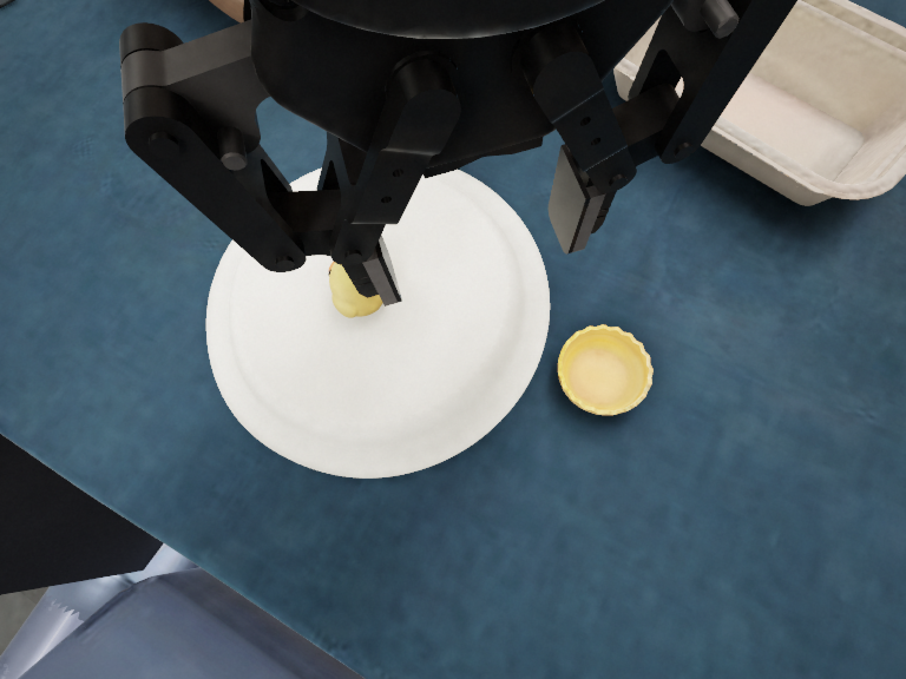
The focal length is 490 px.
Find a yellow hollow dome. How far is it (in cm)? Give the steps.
Location: (595, 355)
Edge pixels: (558, 369), (653, 369)
Size in the image = 653 − 558 = 95 px
Actual size ≈ 4.7 cm
Distance from the camera = focal length × actual size / size in the image = 490 × 4.7 / 95 = 24.2 cm
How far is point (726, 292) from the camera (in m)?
0.279
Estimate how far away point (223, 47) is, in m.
0.090
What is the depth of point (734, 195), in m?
0.299
